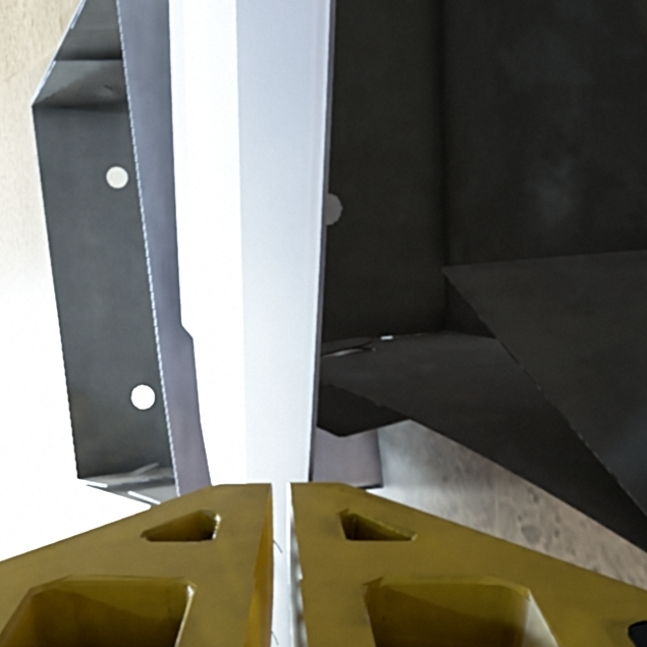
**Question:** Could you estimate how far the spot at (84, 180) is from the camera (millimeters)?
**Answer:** 567mm

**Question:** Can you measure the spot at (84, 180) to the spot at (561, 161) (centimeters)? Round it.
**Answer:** 34cm

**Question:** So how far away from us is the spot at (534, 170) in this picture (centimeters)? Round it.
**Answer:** 29cm

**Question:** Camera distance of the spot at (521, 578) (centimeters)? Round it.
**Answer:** 7cm

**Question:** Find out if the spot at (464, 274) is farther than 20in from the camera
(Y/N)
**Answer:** N

